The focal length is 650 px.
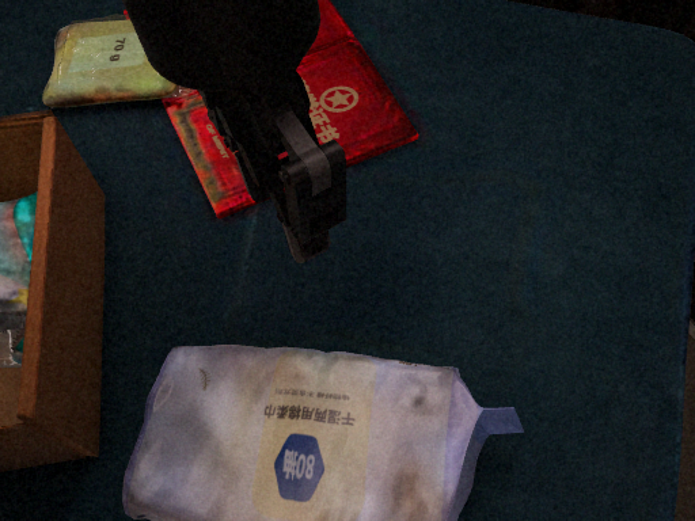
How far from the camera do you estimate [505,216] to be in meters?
0.596

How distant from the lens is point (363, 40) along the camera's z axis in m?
0.713

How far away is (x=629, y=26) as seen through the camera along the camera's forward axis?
0.712 meters

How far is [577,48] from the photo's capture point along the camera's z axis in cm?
69.8

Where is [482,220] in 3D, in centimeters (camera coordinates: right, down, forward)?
(12.4, -3.7, 59.5)

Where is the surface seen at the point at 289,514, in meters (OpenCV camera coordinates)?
(-0.034, 0.149, 0.379)

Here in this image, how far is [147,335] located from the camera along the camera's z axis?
0.548m

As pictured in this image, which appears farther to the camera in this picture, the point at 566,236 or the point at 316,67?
the point at 316,67

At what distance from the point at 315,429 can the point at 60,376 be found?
7.45 inches

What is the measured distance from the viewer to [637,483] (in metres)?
0.479

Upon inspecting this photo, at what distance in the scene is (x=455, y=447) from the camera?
39.3 centimetres

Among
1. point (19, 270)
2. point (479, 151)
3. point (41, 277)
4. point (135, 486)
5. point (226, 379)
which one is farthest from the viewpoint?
point (479, 151)

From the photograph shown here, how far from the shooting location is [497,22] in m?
0.721

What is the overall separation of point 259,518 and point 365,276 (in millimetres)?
245

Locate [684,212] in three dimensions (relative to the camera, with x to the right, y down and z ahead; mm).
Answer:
(309, -44, 593)

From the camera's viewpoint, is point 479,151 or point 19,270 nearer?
point 19,270

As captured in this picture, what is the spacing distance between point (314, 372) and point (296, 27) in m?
0.235

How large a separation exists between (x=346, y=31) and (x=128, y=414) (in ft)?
1.497

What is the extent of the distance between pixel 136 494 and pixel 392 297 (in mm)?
262

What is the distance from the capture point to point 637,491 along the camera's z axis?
0.476m

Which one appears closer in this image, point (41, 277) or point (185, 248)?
point (41, 277)

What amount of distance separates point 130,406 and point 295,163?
0.341 m

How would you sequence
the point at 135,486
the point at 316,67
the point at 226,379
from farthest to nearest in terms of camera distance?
1. the point at 316,67
2. the point at 226,379
3. the point at 135,486
